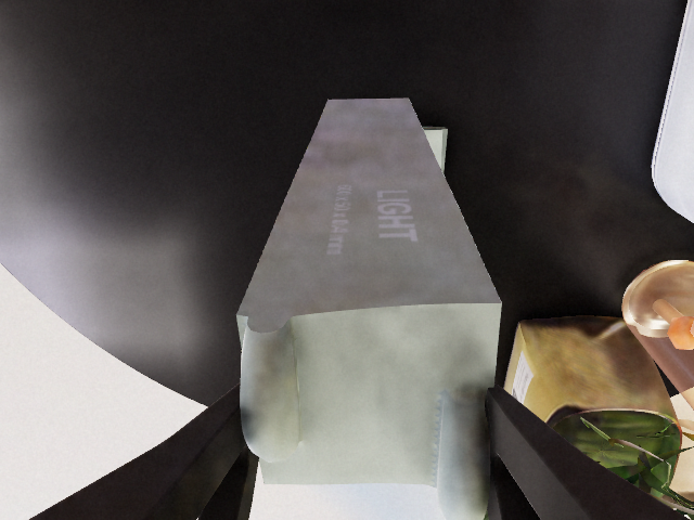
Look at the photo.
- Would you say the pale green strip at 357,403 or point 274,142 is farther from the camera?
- point 274,142
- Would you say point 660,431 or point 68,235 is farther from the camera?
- point 68,235
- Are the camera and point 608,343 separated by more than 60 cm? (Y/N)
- N
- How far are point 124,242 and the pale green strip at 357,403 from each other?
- 34.7 cm
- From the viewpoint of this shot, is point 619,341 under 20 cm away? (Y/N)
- N
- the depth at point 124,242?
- 40.6 cm
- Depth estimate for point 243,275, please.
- 41.4 cm
